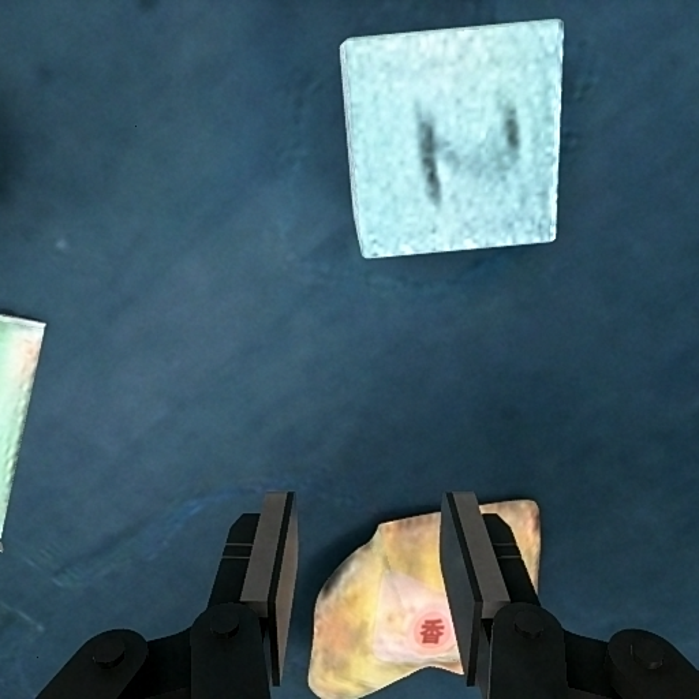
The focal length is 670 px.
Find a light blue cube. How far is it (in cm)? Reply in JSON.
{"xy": [430, 112], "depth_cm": 21.6}
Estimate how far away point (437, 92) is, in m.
0.213
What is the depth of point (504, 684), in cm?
10.6
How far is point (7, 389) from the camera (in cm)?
32.7
